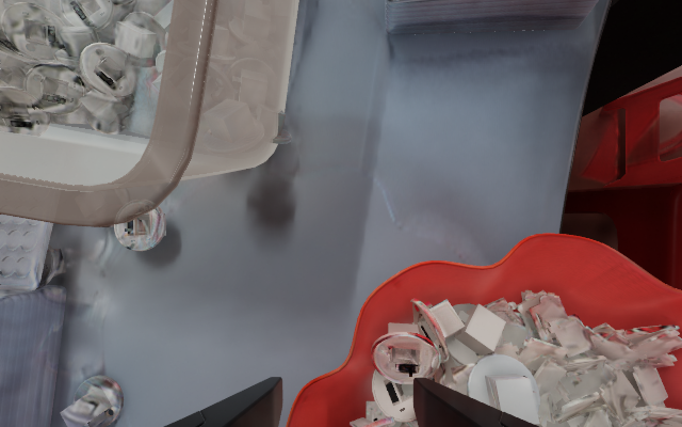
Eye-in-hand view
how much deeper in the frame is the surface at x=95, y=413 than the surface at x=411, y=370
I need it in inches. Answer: 1.6 inches.
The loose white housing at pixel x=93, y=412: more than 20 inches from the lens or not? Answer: No.
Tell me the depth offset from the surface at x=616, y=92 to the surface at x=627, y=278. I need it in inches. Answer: -12.4 inches.
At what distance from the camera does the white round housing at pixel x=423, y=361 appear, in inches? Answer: 5.9 inches.
